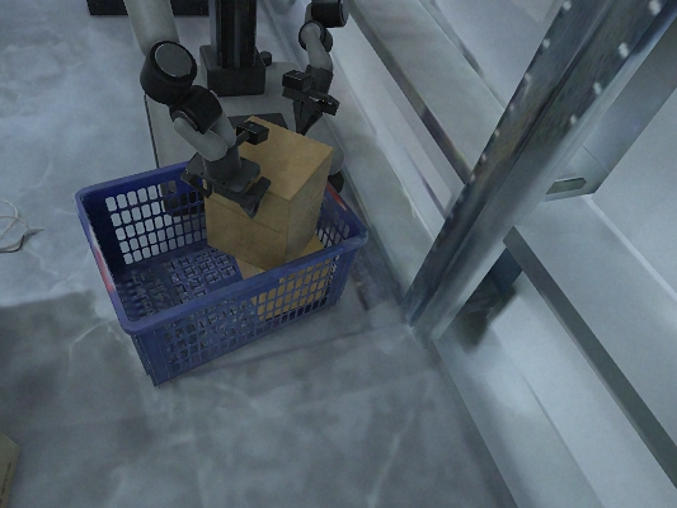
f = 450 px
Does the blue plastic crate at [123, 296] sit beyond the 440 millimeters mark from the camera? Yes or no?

yes

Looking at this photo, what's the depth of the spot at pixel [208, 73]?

approximately 1164 millimeters

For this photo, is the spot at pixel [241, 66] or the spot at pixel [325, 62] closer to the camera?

the spot at pixel [325, 62]

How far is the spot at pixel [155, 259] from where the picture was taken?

approximately 1089 millimeters

